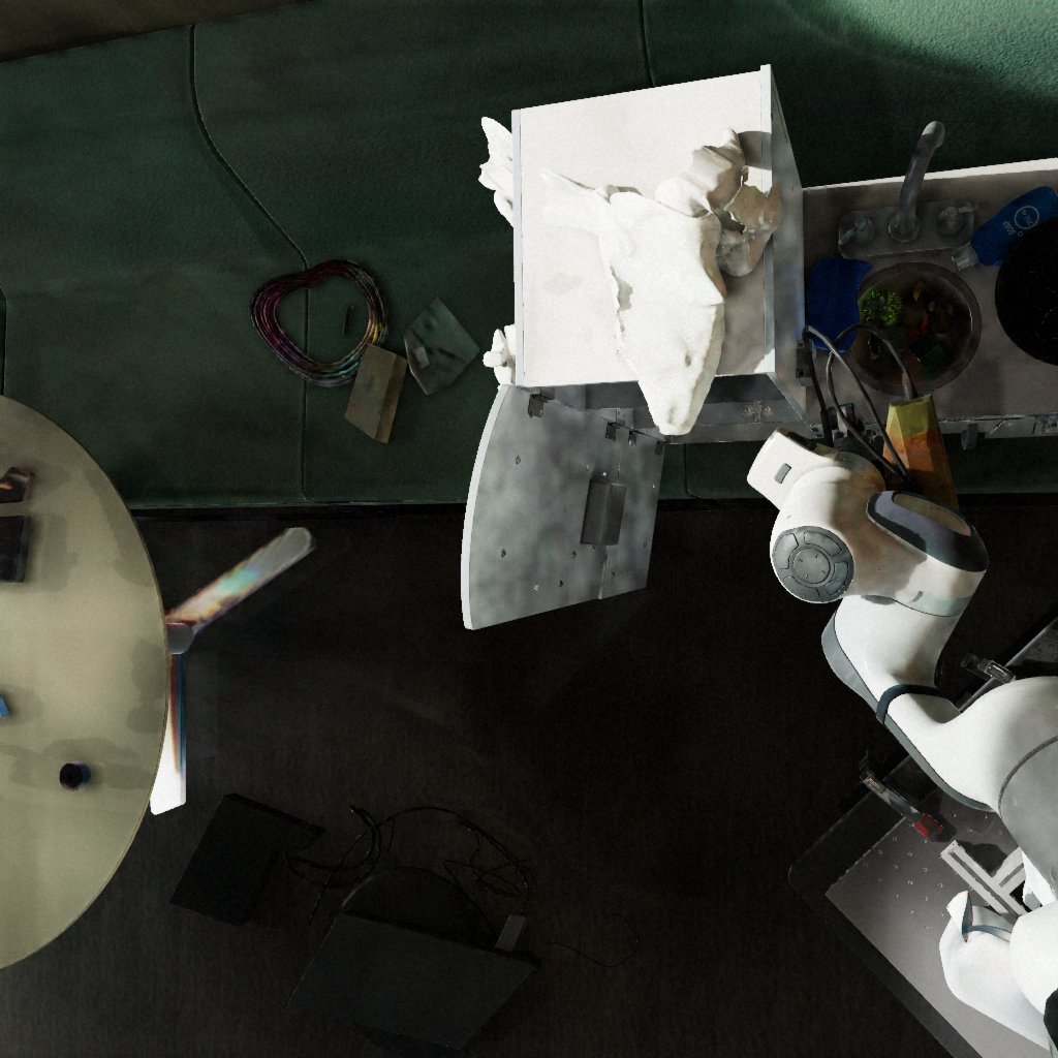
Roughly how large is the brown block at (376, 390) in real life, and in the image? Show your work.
Actual span ≈ 15.8 cm
Endpoints: (365, 432), (388, 351)
Apparent span = sqrt((388 - 365)^2 + (432 - 351)^2) = 84 px
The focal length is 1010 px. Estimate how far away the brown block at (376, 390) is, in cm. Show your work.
Depth = focal length * actual span / apparent span = 1010 * 15.8 / 84 = 190.0 cm
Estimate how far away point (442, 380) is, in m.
1.910
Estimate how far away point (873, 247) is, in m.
1.253
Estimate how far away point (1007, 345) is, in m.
1.218
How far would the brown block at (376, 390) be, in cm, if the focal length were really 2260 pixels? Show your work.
Depth = focal length * actual span / apparent span = 2260 * 15.8 / 84 = 425.1 cm
